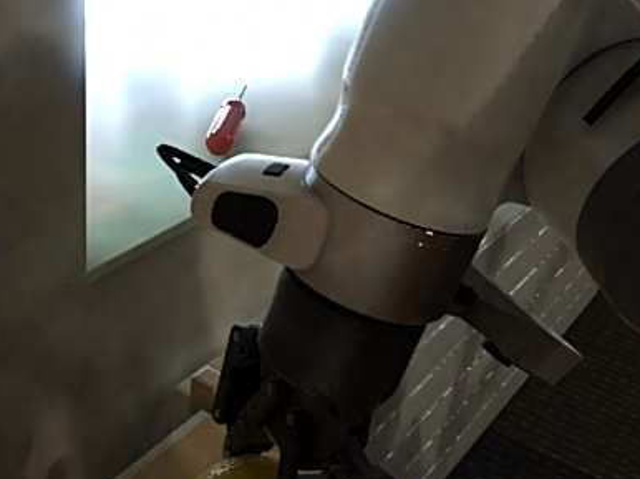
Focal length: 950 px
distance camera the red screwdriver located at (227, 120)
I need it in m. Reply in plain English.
It's 0.933 meters away.
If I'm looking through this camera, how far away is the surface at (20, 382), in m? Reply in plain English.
Depth: 0.693 meters.
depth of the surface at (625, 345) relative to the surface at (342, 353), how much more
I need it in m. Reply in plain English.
1.696 meters more distance.
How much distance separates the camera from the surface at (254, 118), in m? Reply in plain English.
That's 1.019 meters.
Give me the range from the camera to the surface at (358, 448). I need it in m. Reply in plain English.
Roughly 0.453 meters.
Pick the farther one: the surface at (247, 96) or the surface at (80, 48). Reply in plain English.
I think the surface at (247, 96).
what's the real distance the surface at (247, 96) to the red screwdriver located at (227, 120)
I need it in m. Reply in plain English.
Best guess: 0.145 meters.
